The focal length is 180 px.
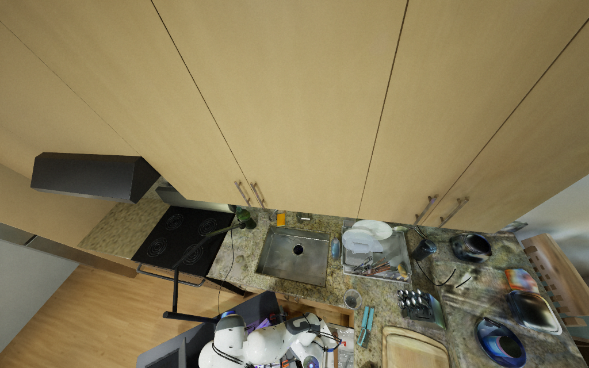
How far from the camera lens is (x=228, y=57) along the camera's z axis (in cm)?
45.0

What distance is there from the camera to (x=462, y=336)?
0.92m

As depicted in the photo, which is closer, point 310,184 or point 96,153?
point 310,184

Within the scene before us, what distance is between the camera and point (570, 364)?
0.81 m

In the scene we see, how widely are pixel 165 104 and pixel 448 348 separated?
5.693ft

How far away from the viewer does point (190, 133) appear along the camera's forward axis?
688 millimetres

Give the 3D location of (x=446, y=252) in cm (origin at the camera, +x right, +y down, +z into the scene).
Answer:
(97.5, 43.9, 117.1)

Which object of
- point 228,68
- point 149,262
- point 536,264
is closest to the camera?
point 228,68

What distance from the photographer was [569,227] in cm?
107.4

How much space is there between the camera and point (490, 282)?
103.9cm

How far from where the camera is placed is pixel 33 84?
0.66 m

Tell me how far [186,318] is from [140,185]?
0.76 meters

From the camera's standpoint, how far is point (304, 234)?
1.60 metres

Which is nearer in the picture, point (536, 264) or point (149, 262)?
point (536, 264)

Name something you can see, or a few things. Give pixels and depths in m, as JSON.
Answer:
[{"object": "clear cup", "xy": [350, 302], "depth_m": 1.166}, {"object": "snack bag", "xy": [514, 275], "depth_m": 1.011}, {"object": "wall cupboard door", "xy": [535, 165], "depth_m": 0.499}]

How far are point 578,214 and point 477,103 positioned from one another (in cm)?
130.7

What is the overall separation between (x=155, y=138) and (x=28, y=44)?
37.8cm

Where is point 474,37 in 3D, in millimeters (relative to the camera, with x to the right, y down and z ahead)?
(331, -270, 334)
